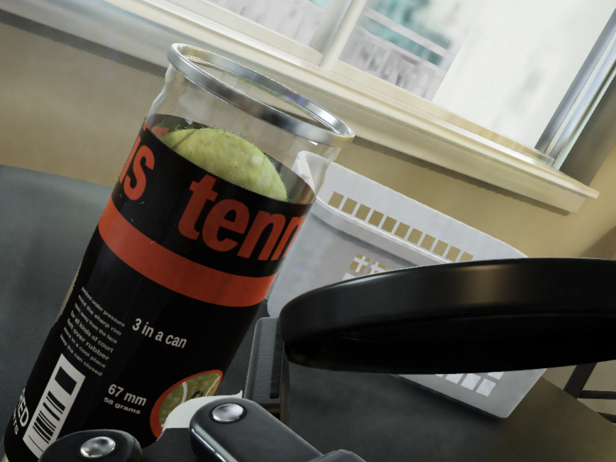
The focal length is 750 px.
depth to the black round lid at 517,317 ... 160 mm
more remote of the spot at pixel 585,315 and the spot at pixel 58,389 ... The spot at pixel 58,389
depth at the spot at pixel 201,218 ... 258 mm
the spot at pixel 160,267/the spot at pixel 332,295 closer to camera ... The spot at pixel 332,295
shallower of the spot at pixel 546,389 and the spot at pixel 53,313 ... The spot at pixel 53,313
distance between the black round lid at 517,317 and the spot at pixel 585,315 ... 14 mm
